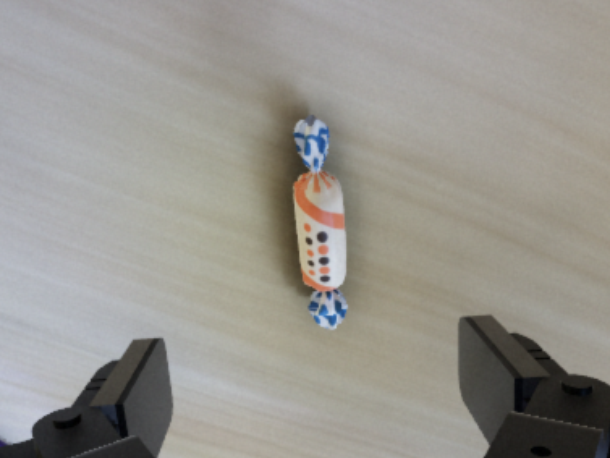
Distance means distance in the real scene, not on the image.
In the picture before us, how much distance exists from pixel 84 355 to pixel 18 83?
0.101 meters

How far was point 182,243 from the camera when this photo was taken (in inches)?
7.77

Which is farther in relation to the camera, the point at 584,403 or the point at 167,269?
the point at 167,269

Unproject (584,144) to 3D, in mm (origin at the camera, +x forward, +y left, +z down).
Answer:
(184, -81, -24)

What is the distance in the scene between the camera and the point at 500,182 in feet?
0.622

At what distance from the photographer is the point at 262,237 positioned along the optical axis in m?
0.197

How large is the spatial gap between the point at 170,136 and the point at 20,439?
0.498 ft

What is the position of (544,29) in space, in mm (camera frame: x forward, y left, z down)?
(167, -63, -52)

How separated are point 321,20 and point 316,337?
109mm

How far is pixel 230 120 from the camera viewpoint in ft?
0.581

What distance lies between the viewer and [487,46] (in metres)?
0.169

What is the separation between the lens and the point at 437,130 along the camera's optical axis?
18.1cm

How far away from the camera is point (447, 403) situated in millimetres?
238

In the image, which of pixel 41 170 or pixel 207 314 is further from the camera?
pixel 207 314

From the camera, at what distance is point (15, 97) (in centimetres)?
17.1

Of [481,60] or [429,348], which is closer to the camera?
[481,60]

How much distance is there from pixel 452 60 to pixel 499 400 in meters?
0.093

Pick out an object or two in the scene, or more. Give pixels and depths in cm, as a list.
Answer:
- candy [324,191]: 17.4 cm
